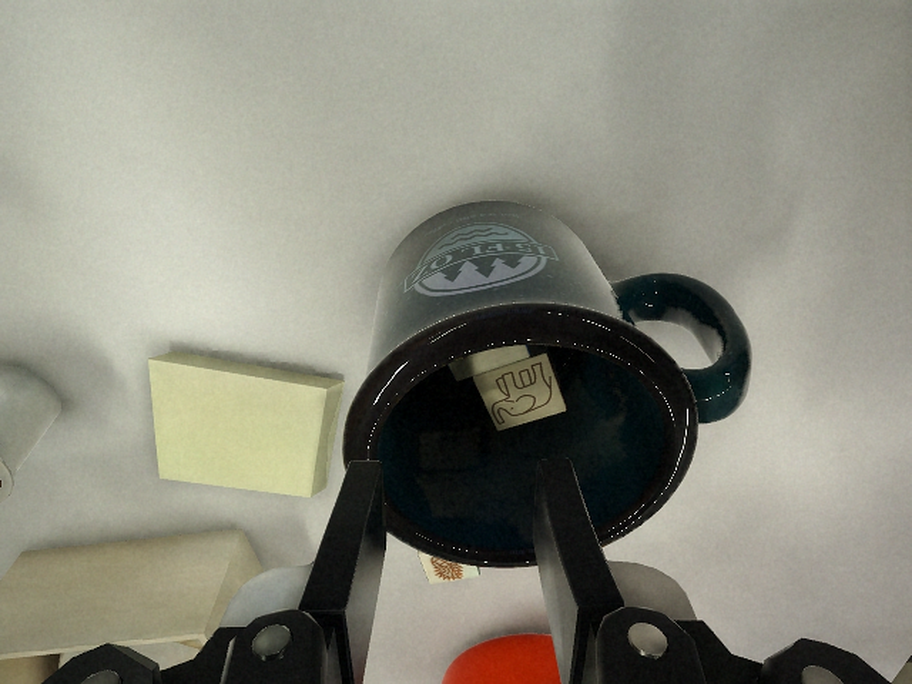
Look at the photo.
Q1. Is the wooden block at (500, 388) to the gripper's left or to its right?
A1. right

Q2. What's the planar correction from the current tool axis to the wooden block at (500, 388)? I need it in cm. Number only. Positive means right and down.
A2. (1.6, 1.5)

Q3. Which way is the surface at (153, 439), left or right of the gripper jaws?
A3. left

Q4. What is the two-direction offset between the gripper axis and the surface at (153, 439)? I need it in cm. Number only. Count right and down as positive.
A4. (-15.5, 6.9)

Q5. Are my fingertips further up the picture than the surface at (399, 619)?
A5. yes

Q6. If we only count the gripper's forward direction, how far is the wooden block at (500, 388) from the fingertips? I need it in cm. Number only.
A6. 8.3

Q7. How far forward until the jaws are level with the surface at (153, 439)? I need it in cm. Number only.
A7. 13.3

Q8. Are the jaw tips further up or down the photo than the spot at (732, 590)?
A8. up

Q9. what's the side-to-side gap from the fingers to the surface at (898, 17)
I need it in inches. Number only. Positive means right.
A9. 5.8

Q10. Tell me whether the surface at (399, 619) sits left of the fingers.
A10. yes

